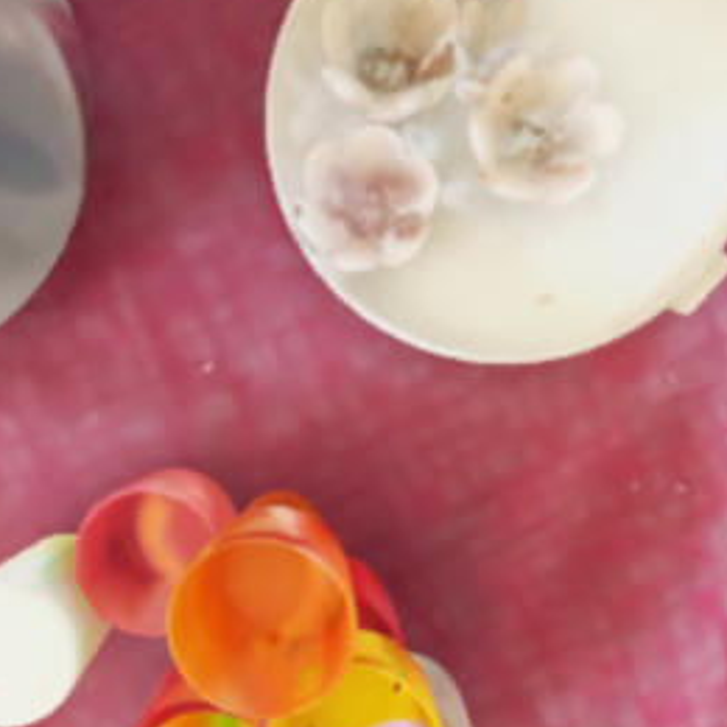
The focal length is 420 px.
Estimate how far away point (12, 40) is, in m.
0.073
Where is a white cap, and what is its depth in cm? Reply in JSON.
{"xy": [20, 658], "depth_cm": 7.8}
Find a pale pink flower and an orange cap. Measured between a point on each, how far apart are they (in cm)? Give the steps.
Pale pink flower: at (546, 169), depth ≈ 8.2 cm
Orange cap: at (233, 633), depth ≈ 8.0 cm
Gap in the image plane ≈ 10.7 cm
Depth gap = 8.2 − 8.0 = 0.2 cm
Distance = √(gap in the image plane² + depth gap²) = √(10.7² + 0.2²) = 10.7 cm
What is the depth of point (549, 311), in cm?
8.8
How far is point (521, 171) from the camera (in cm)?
8.3
